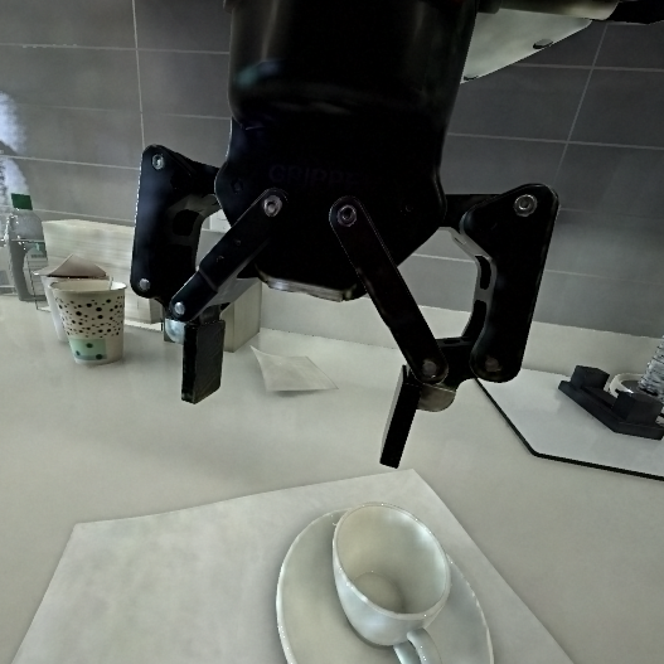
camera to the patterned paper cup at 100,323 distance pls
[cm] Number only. 39.9
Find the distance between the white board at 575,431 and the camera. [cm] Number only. 41.2
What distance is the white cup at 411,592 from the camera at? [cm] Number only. 17.5
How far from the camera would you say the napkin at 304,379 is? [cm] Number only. 44.3
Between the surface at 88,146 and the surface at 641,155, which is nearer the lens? surface at 641,155
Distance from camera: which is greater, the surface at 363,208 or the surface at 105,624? surface at 105,624
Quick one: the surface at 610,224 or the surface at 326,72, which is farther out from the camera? surface at 610,224
